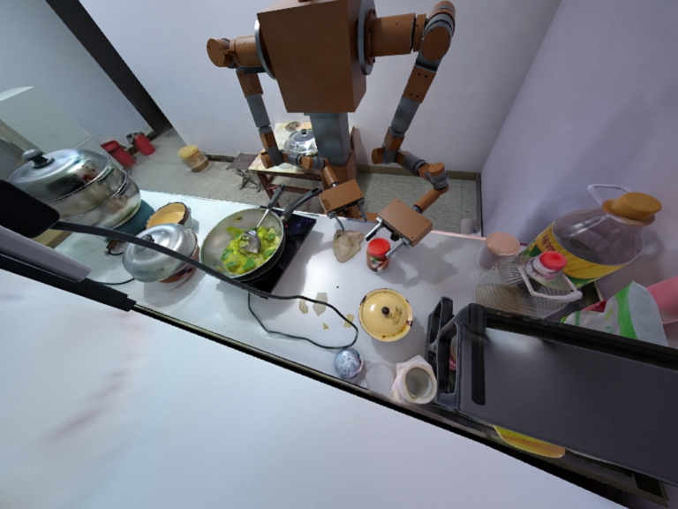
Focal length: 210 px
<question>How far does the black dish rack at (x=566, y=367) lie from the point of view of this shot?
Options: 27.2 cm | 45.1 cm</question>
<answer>27.2 cm</answer>
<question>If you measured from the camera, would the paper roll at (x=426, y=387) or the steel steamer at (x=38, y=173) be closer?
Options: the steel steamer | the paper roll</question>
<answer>the paper roll</answer>
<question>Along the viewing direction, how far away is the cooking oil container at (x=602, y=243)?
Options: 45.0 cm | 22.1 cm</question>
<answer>45.0 cm</answer>
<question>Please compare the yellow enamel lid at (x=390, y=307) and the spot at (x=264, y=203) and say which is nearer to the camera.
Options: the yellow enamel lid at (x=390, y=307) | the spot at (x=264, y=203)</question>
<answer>the yellow enamel lid at (x=390, y=307)</answer>
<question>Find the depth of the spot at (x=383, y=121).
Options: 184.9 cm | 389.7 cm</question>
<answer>184.9 cm</answer>
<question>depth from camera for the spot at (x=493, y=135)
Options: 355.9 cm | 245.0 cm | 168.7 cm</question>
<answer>168.7 cm</answer>
